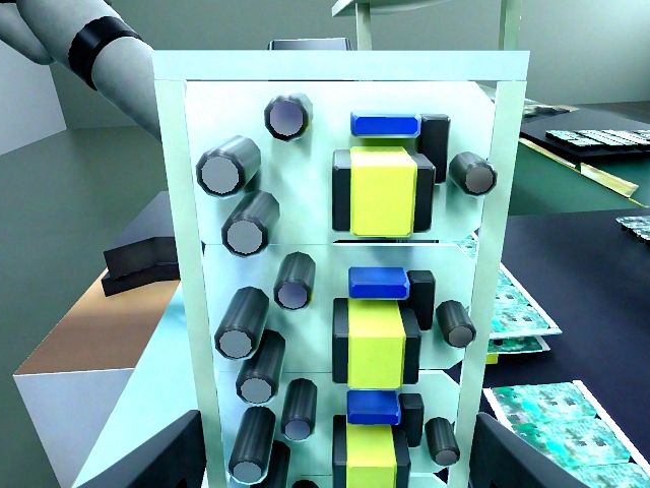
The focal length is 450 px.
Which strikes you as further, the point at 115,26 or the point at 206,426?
the point at 115,26

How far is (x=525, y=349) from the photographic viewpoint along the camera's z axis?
1.051 feet

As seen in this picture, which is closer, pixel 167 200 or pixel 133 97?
pixel 133 97

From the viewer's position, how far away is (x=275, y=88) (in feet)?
0.257

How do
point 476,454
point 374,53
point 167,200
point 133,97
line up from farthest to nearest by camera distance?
point 167,200
point 133,97
point 476,454
point 374,53

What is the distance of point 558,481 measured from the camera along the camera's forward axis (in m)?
0.072

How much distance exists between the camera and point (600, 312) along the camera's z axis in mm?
381

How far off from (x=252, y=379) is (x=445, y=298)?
0.135 feet

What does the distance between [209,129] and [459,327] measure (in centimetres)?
5.8

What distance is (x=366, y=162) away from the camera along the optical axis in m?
0.069

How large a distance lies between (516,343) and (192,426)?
285 mm

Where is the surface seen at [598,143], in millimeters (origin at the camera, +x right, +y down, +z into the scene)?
(614, -224, 1008)

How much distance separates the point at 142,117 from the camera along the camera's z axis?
15.25 inches

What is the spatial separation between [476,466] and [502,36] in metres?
1.288

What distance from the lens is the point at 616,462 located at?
234 millimetres

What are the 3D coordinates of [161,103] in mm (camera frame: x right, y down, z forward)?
(-28, -25, 80)

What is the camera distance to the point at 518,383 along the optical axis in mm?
311
